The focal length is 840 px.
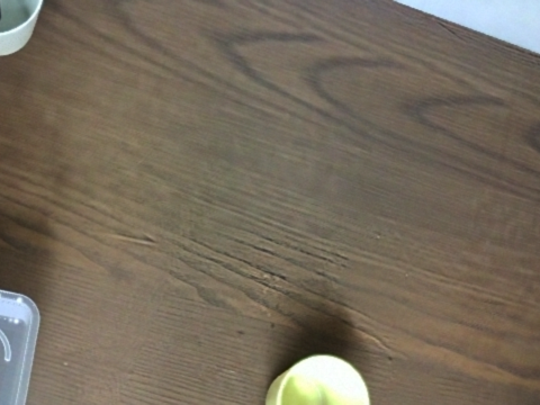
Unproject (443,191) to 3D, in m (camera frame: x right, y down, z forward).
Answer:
(0.173, -0.011, 0.835)

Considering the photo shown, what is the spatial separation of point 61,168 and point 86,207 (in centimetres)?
4.2

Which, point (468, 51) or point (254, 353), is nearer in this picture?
point (254, 353)

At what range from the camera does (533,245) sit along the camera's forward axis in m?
0.847

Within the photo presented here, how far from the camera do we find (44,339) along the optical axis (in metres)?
0.711

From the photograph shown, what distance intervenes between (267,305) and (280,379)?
9.2 centimetres

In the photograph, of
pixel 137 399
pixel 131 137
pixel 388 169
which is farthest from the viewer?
pixel 388 169

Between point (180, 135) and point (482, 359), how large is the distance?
358 millimetres

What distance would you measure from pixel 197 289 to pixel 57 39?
0.263 meters

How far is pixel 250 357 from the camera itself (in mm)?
752

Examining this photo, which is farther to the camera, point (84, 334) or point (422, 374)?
point (422, 374)

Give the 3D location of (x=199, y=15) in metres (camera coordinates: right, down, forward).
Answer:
(-0.068, -0.181, 0.811)

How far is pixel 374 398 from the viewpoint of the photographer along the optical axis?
30.38 inches

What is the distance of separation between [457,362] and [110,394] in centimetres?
32.6

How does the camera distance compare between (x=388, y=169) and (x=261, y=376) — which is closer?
(x=261, y=376)

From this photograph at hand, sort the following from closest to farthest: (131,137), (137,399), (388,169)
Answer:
(137,399) → (131,137) → (388,169)

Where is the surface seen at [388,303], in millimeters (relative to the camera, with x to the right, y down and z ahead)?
(112, 95, 795)

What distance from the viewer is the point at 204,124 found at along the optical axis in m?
0.788

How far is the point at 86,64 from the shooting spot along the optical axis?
2.534 feet

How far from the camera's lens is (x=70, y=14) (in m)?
0.779

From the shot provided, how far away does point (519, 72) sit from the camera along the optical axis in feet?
2.912

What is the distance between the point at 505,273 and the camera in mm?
833

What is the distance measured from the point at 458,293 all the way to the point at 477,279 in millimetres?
25
